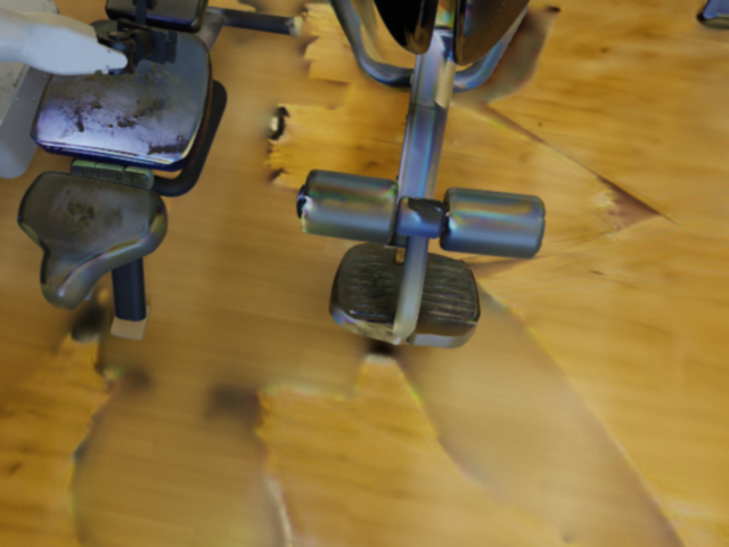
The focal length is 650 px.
[INFO] the weight bench near x=127, y=147 camera range: 1.49 m
[INFO] depth at the point at x=92, y=301: 1.82 m
[INFO] true distance the weight bench near x=127, y=147 to the point at x=332, y=269: 0.66 m
[INFO] camera range gap the point at x=265, y=40 over the point at x=346, y=472: 0.45 m
[INFO] Euclidean distance the point at x=394, y=419 to the point at x=92, y=301: 0.90 m
[INFO] the point at x=722, y=516 camera range: 1.69 m
